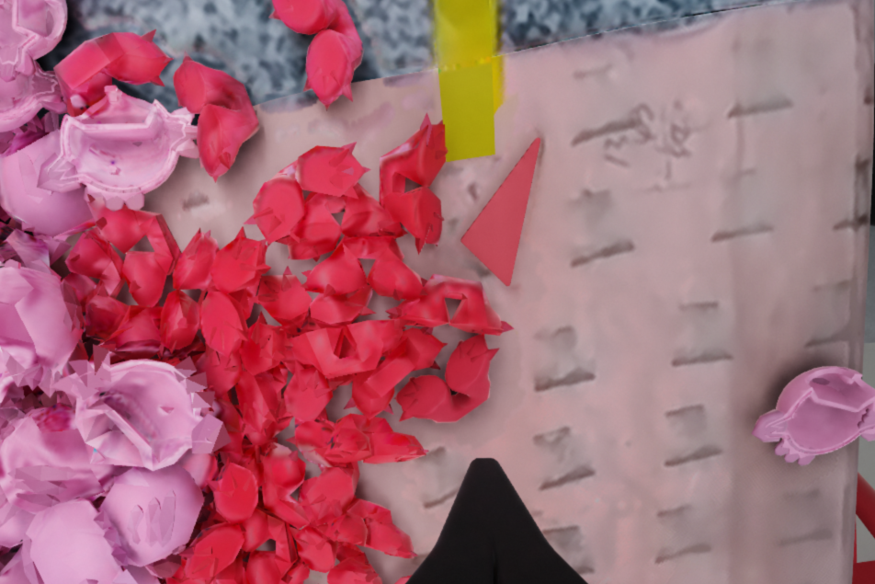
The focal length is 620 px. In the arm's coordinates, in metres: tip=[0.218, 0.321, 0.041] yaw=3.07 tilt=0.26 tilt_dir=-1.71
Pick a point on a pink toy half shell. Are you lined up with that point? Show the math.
Pink toy half shell: at (811, 430)
Spot straight below the gripper: (473, 378)
Error right in the image ≈ 0.103 m
Error up in the image ≈ -0.022 m
Image right, in the arm's axes = (cos(yaw), sin(yaw)) = (cos(3.07), sin(3.07)) = (-0.997, 0.072)
Image up, in the arm's axes = (-sin(yaw), cos(yaw)) = (-0.072, -0.997)
Move = error right × image right + error up × image up = 0.103 × (-0.997, 0.072) + (-0.022) × (-0.072, -0.997) = (-0.101, 0.029) m
New position = tip + move = (0.218, 0.321) + (-0.101, 0.029) = (0.117, 0.350) m
Length of the move = √((-0.101)² + 0.029²) = 0.105 m
Lined up (within 0.02 m)? 0.105 ≥ 0.02, so no
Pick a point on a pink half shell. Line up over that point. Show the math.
Pink half shell: at (126, 135)
Spot straight below the gripper: (473, 378)
Error right in the image ≈ -0.094 m
Error up in the image ≈ 0.068 m
Image right, in the arm's axes = (cos(yaw), sin(yaw)) = (cos(3.07), sin(3.07)) = (-0.997, 0.072)
Image up, in the arm's axes = (-sin(yaw), cos(yaw)) = (-0.072, -0.997)
Move = error right × image right + error up × image up = -0.094 × (-0.997, 0.072) + 0.068 × (-0.072, -0.997) = (0.089, -0.075) m
New position = tip + move = (0.218, 0.321) + (0.089, -0.075) = (0.307, 0.246) m
Length of the move = √(0.089² + (-0.075)²) = 0.116 m
Already lined up (within 0.02 m)? 0.116 ≥ 0.02, so no
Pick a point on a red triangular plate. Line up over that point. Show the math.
Red triangular plate: at (502, 237)
Spot straight below the gripper: (473, 378)
Error right in the image ≈ 0.009 m
Error up in the image ≈ 0.039 m
Image right, in the arm's axes = (cos(yaw), sin(yaw)) = (cos(3.07), sin(3.07)) = (-0.997, 0.072)
Image up, in the arm's axes = (-sin(yaw), cos(yaw)) = (-0.072, -0.997)
Move = error right × image right + error up × image up = 0.009 × (-0.997, 0.072) + 0.039 × (-0.072, -0.997) = (-0.012, -0.038) m
New position = tip + move = (0.218, 0.321) + (-0.012, -0.038) = (0.206, 0.283) m
Length of the move = √((-0.012)² + (-0.038)²) = 0.040 m
Already lined up (within 0.02 m)? 0.040 ≥ 0.02, so no
